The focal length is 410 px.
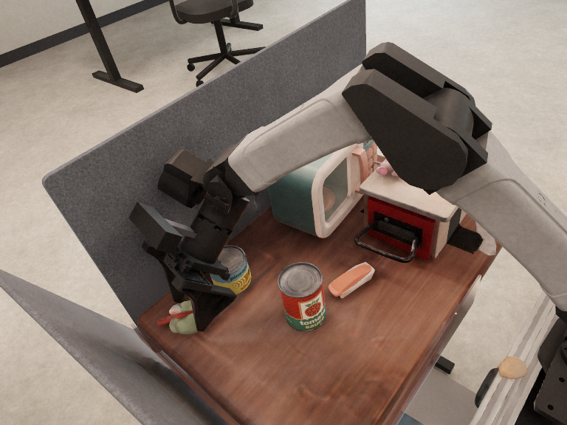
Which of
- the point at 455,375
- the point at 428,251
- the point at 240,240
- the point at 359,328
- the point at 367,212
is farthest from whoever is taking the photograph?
the point at 455,375

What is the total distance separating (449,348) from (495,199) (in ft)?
3.325

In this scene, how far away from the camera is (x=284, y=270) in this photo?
0.599m

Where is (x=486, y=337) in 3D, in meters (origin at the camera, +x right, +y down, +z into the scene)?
(0.616, 0.381, 1.259)

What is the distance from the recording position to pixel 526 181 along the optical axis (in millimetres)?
388

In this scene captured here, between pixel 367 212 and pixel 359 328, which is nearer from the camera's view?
pixel 359 328

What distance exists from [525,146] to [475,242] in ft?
4.975

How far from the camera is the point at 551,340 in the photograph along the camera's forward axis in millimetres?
531

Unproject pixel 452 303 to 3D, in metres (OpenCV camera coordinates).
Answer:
(0.248, 0.134, 0.609)

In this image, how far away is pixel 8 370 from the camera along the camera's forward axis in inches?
55.63

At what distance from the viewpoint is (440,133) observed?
0.338m

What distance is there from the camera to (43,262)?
1.796 meters

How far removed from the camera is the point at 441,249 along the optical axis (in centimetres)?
68.1

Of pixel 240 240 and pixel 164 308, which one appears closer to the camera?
pixel 164 308

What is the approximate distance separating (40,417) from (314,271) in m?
1.175

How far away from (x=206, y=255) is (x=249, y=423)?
223 mm

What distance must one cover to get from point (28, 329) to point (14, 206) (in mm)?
892

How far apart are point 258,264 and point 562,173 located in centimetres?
162.0

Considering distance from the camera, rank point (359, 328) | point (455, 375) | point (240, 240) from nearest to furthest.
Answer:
point (359, 328), point (240, 240), point (455, 375)

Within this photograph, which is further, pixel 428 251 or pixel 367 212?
pixel 367 212

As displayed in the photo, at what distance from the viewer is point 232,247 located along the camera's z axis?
0.688 meters

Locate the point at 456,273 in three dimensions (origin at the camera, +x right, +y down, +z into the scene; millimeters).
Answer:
(271, 95, 648)

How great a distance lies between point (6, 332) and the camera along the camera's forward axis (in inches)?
60.49
